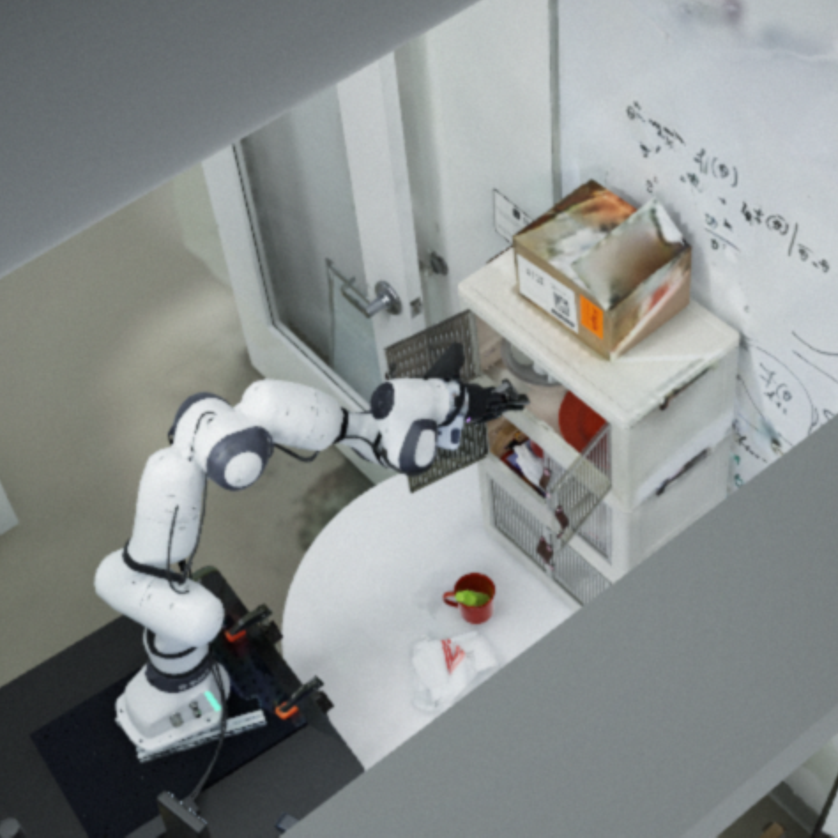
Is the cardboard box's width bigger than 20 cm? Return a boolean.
True

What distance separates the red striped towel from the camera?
356 cm

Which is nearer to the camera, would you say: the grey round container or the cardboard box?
The cardboard box

